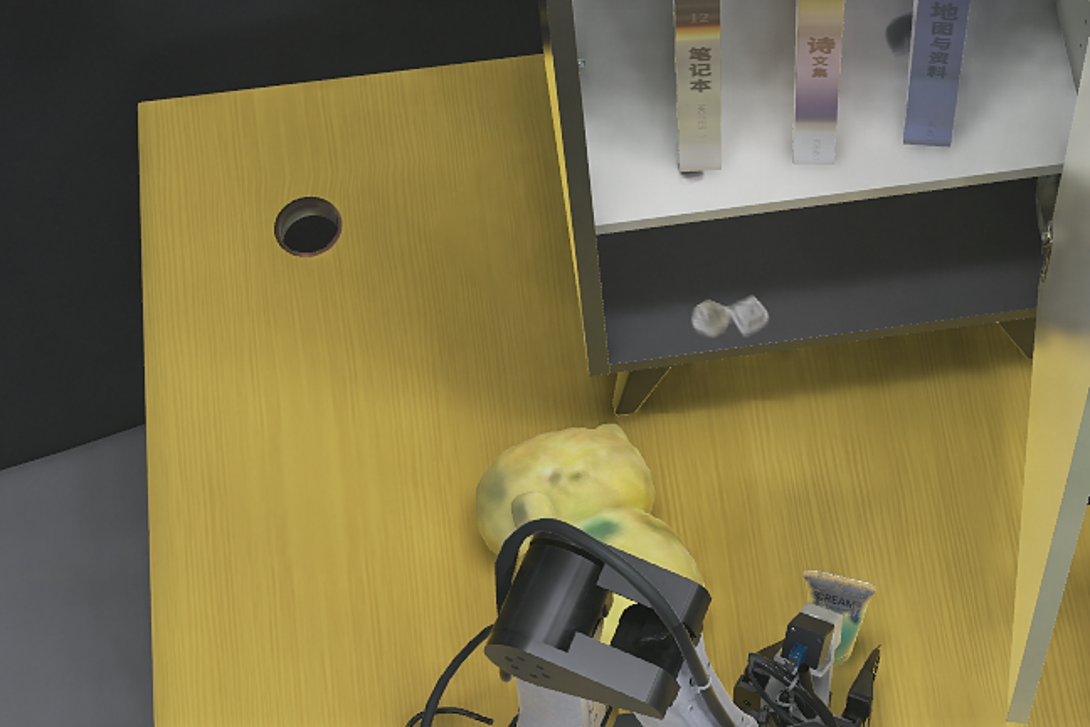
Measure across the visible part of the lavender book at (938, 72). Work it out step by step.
Real size ≈ 3.6 cm
Edge pixels: (908, 70), (960, 74)
Size in the image = sqrt((960 - 908)^2 + (74 - 70)^2) = 52 px
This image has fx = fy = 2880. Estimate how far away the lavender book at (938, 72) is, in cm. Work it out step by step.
Depth = focal length * real size / size in the image = 2880 * 3.6 / 52 = 199.4 cm
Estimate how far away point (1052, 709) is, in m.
2.25
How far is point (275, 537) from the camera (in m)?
2.38
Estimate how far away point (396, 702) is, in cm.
230.9
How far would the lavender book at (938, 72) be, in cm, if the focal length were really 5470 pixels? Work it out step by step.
Depth = focal length * real size / size in the image = 5470 * 3.6 / 52 = 378.7 cm
